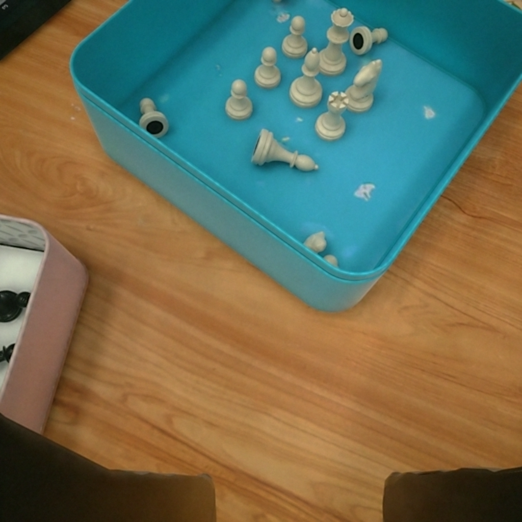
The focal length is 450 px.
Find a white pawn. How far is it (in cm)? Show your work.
Position in the image: (159, 128)
Opposite edges: (140, 106), (163, 134)
Size in pixels = sqrt((163 - 140)^2 + (134 - 106)^2) = 36 px
Physical size: about 2.3 cm
Distance = focal length * physical size / size in pixels = 450 * 2.3 / 36 = 28.8 cm
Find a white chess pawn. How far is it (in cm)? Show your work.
Position in the image: (264, 72)
Opposite edges: (267, 47), (267, 89)
Size in pixels = 89 - 47 = 42 px
Physical size: about 2.5 cm
Distance = focal length * physical size / size in pixels = 450 * 2.5 / 42 = 26.8 cm
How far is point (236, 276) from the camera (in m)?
0.25
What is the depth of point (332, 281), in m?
0.20
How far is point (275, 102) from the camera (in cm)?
28.2
